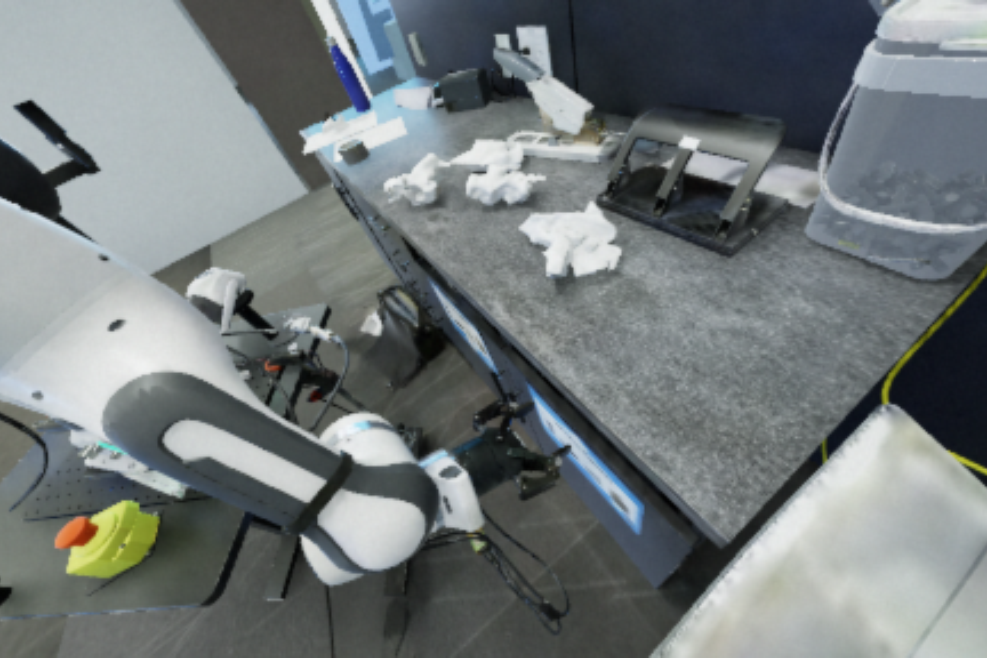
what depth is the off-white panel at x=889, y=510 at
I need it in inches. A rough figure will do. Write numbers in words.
Ten inches.

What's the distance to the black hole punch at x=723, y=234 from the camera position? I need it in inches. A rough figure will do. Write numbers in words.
Twenty-one inches.

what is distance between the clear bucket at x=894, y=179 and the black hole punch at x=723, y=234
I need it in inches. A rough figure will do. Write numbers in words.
Seven inches.

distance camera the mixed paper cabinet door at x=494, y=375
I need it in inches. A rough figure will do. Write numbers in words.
Thirty-three inches.

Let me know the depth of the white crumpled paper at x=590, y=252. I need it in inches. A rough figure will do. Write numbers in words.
Twenty-two inches.

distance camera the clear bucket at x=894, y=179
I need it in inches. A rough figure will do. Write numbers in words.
Fifteen inches.

